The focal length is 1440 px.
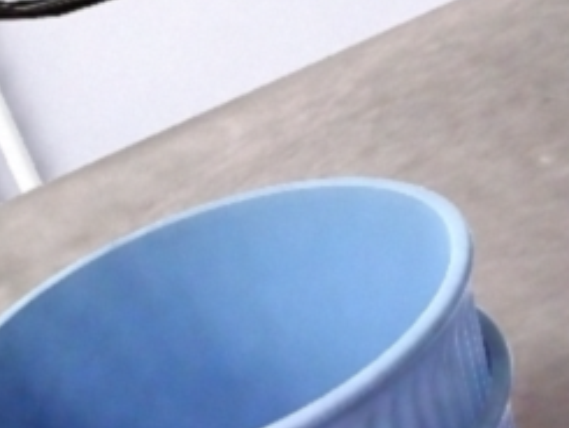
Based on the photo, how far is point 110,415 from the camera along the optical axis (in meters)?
0.244

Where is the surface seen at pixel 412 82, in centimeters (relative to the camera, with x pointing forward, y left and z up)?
(65.4, -5.7, 5.9)

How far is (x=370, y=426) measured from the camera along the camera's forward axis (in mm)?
179

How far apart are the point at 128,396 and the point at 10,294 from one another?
354 mm

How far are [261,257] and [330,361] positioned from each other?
0.87 inches

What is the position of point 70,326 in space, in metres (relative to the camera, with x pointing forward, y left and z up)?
(0.240, 0.036, -0.019)

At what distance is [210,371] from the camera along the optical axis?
0.252m

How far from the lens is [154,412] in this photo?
0.249 meters

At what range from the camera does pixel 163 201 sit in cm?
62.6

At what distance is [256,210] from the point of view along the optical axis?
0.798 ft

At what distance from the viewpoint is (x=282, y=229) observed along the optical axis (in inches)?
9.57

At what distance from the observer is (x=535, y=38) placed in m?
0.650

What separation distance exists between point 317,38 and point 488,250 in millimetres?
979

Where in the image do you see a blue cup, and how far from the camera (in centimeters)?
[247,424], 25.5 centimeters

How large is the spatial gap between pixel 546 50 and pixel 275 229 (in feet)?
1.350
